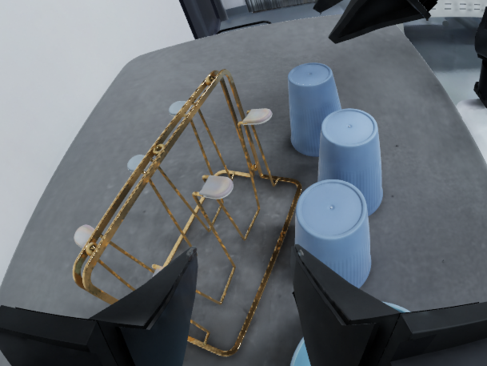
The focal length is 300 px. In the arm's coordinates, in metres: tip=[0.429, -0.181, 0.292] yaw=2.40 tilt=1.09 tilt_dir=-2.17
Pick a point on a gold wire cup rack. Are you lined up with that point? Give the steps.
Gold wire cup rack: pixel (212, 187)
Where the gripper would land, going straight down: (294, 337)
Error right in the image ≈ -0.036 m
Error up in the image ≈ 0.088 m
Image right, in the arm's axes = (cos(yaw), sin(yaw)) = (cos(2.40), sin(2.40)) = (-0.737, 0.675)
Image up, in the arm's axes = (-sin(yaw), cos(yaw)) = (-0.675, -0.737)
Move = error right × image right + error up × image up = -0.036 × (-0.737, 0.675) + 0.088 × (-0.675, -0.737) = (-0.033, -0.089) m
New position = tip + move = (0.429, -0.181) + (-0.033, -0.089) = (0.396, -0.270) m
Length of the move = √((-0.033)² + (-0.089)²) = 0.095 m
Lined up (within 0.02 m)? 0.095 ≥ 0.02, so no
